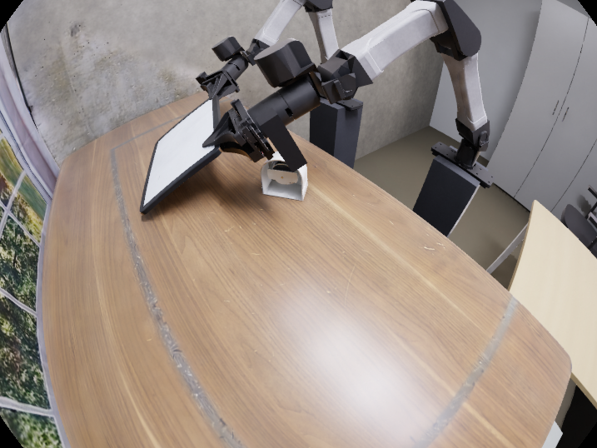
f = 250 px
| the whiteboard at 177,151 depth from viewpoint | 45.0 cm. |
| the spot at 199,294 compared to the spot at 296,445, nearer | The spot at 296,445. |
| the spot at 313,276 distance from lens | 35.3 cm. |
